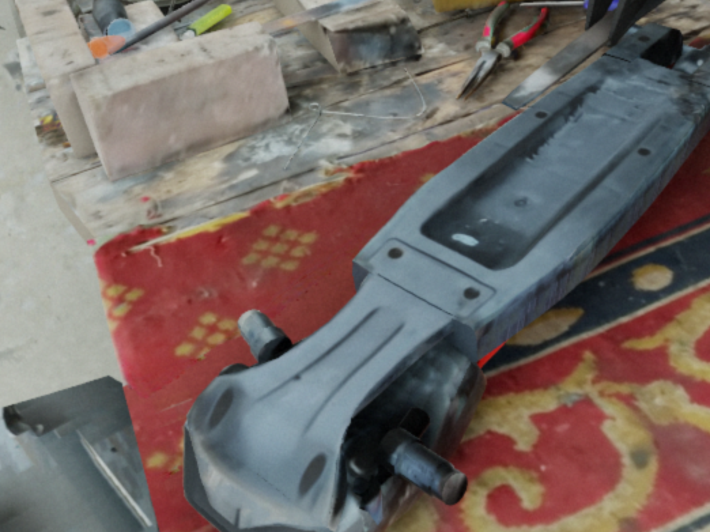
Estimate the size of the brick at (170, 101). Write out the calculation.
Actual size ~ 19.9 cm
Endpoints: (88, 128), (280, 67)
Size in the image = sqrt((280 - 88)**2 + (128 - 67)**2) = 201 px
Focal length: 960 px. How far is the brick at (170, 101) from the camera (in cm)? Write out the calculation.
Depth = focal length * actual size / size in the image = 960 * 19.9 / 201 = 95.0 cm
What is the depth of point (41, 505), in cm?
102.8
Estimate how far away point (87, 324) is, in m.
1.63
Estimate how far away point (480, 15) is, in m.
1.16
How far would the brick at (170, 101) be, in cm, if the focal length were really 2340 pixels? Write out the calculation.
Depth = focal length * actual size / size in the image = 2340 * 19.9 / 201 = 231.7 cm
